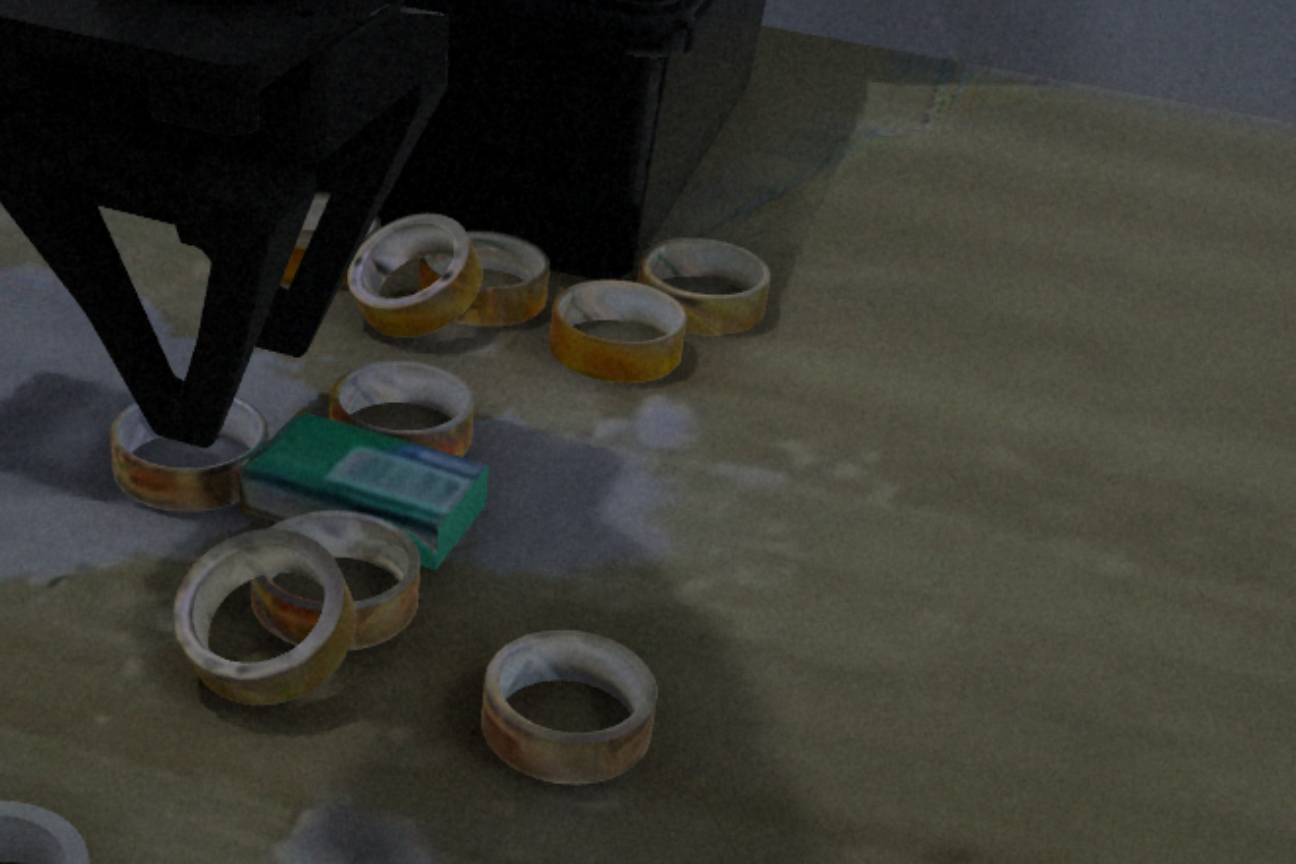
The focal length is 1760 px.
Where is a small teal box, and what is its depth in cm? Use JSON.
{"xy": [354, 470], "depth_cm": 40.9}
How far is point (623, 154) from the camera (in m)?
0.50
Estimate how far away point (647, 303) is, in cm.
49.9
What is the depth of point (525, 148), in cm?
50.4
